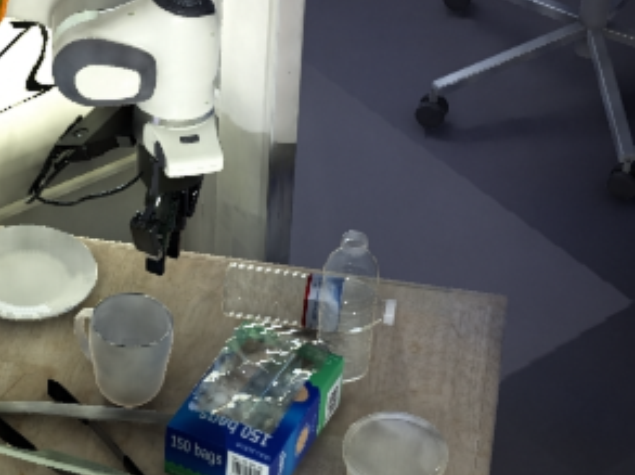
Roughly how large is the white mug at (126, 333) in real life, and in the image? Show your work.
Real size ~ 12.2 cm
Edge pixels: (109, 297), (155, 394)
Size in the image = sqrt((155 - 109)**2 + (394 - 297)**2) = 107 px
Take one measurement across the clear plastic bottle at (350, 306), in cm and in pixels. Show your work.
Real size ~ 6.1 cm
Edge pixels: (320, 304), (374, 309)
Size in the image = sqrt((374 - 320)**2 + (309 - 304)**2) = 54 px
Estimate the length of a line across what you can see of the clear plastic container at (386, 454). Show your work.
Real size ~ 10.3 cm
Edge pixels: (347, 472), (443, 472)
Size in the image = 443 - 347 = 96 px
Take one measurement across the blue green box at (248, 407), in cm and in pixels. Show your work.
Real size ~ 14.8 cm
Edge pixels: (203, 377), (309, 447)
Size in the image = sqrt((309 - 203)**2 + (447 - 377)**2) = 127 px
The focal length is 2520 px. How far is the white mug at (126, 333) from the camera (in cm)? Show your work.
Distance = focal length * real size / size in the image = 2520 * 12.2 / 107 = 287.3 cm
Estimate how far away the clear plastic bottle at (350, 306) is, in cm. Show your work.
Distance = focal length * real size / size in the image = 2520 * 6.1 / 54 = 284.7 cm
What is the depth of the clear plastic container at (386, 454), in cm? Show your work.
Distance = focal length * real size / size in the image = 2520 * 10.3 / 96 = 270.4 cm
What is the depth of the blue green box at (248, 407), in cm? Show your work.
Distance = focal length * real size / size in the image = 2520 * 14.8 / 127 = 293.7 cm
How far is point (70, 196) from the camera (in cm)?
332.9
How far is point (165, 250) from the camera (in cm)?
283.3
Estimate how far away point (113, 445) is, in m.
2.823
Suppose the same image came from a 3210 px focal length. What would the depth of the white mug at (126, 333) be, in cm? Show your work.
Distance = focal length * real size / size in the image = 3210 * 12.2 / 107 = 366.0 cm
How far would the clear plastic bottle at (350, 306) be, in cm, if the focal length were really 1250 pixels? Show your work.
Distance = focal length * real size / size in the image = 1250 * 6.1 / 54 = 141.2 cm
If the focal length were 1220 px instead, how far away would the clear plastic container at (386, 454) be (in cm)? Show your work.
Distance = focal length * real size / size in the image = 1220 * 10.3 / 96 = 130.9 cm
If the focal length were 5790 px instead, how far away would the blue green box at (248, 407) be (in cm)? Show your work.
Distance = focal length * real size / size in the image = 5790 * 14.8 / 127 = 674.7 cm
